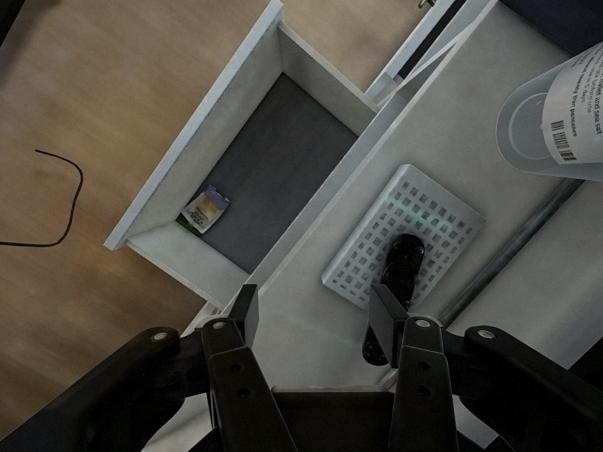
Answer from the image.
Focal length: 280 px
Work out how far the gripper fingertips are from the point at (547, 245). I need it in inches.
10.4 inches
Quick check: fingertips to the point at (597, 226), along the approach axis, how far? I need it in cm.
12.4 centimetres
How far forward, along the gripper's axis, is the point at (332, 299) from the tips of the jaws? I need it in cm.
11.8 centimetres
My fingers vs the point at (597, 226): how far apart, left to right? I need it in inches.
right by 11.0 inches
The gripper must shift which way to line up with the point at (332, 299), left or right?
right
